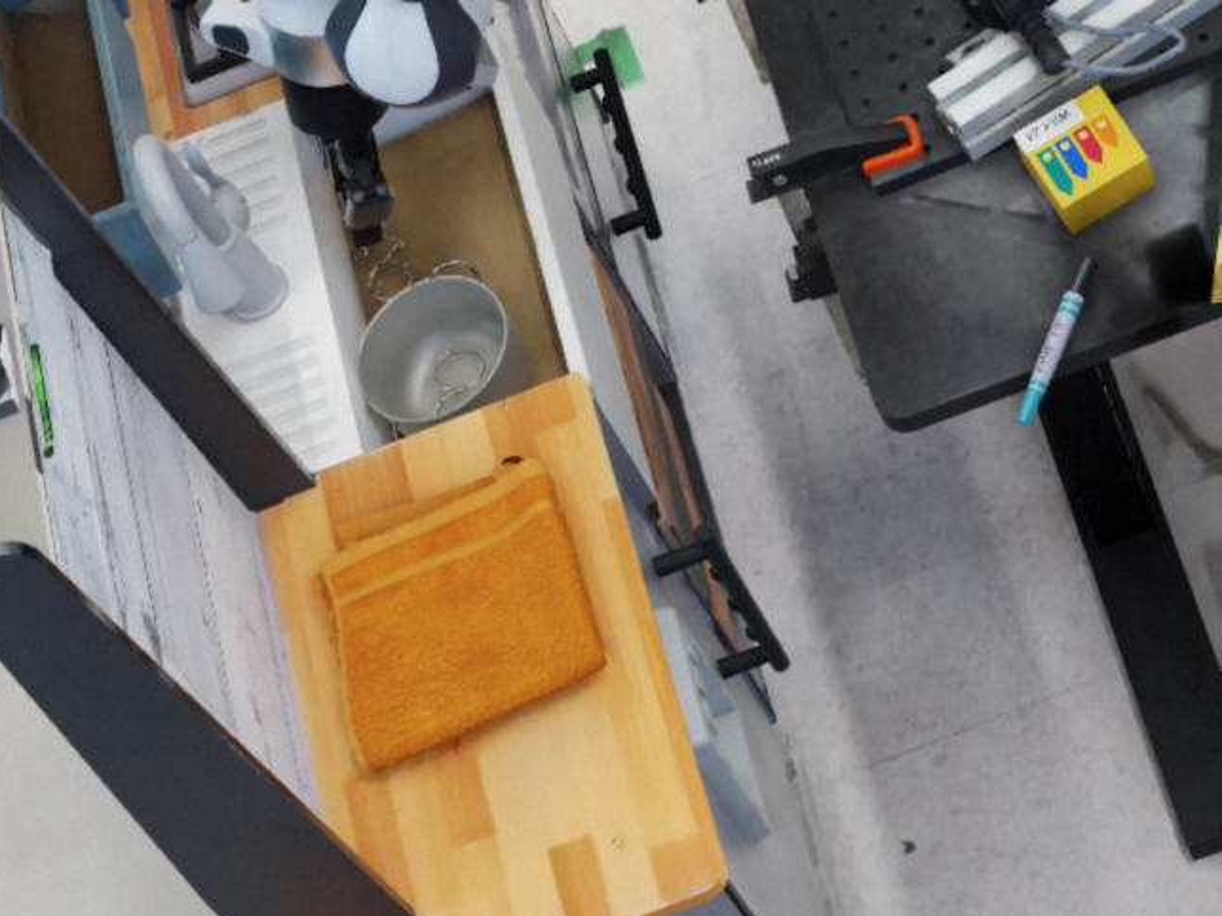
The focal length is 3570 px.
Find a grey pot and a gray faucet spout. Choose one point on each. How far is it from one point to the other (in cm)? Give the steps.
Grey pot: pixel (413, 322), depth ≈ 254.7 cm
Gray faucet spout: pixel (190, 230), depth ≈ 231.6 cm
Difference across the image ≈ 14.6 cm
Depth difference = 254.7 - 231.6 = 23.1 cm
Straight-line distance = sqrt(difference across the image^2 + depth difference^2) = sqrt(14.6^2 + 23.1^2) = 27.3 cm
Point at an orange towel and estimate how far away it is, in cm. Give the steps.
Location: (424, 650)
Edges: (336, 658), (580, 558)
Apparent size = sqrt((580 - 336)^2 + (658 - 558)^2) = 264 px
Physical size ≈ 17.5 cm
Depth = focal length * physical size / apparent size = 3570 * 17.5 / 264 = 236.6 cm
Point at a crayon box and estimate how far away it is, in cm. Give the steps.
Location: (1107, 158)
Edges: (1054, 109), (1115, 208)
Apparent size = sqrt((1115 - 1054)^2 + (208 - 109)^2) = 116 px
Physical size ≈ 7.1 cm
Depth = focal length * physical size / apparent size = 3570 * 7.1 / 116 = 218.5 cm
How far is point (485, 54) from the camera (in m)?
2.437
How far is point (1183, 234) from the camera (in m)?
2.109
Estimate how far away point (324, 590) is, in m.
2.362
